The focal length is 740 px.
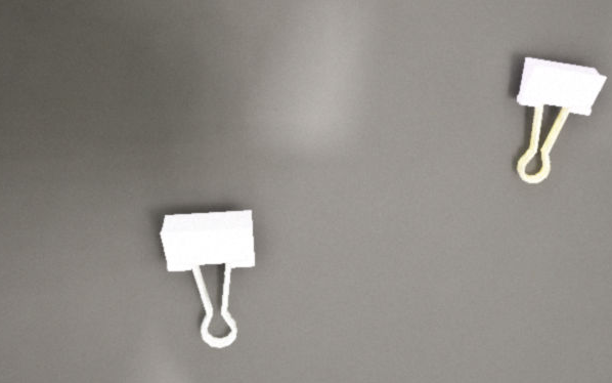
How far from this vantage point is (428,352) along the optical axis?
0.183 metres

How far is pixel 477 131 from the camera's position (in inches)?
6.46

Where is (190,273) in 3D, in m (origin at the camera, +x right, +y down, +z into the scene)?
(-0.027, 0.019, 0.173)

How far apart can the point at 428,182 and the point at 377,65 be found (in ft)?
0.097

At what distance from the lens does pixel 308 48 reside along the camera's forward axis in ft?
0.513

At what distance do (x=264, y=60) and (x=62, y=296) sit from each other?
0.240 feet

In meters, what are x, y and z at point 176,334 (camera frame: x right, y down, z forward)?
(-0.031, 0.034, 0.178)

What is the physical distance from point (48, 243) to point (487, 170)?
0.101 meters

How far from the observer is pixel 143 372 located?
0.596 feet

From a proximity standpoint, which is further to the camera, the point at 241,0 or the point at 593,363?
the point at 593,363

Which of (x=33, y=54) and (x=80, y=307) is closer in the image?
(x=33, y=54)

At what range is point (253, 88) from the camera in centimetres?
15.9

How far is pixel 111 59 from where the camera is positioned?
0.155 m

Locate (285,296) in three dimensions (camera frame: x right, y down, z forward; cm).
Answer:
(-0.5, 2.5, 17.6)

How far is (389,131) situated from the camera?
0.535 feet

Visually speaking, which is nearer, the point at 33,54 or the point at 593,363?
the point at 33,54

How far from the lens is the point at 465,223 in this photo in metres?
0.172

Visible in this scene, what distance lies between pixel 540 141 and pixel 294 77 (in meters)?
0.057

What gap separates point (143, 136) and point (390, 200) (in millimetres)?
57

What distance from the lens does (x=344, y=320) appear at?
0.587ft

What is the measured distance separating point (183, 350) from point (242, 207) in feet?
0.132
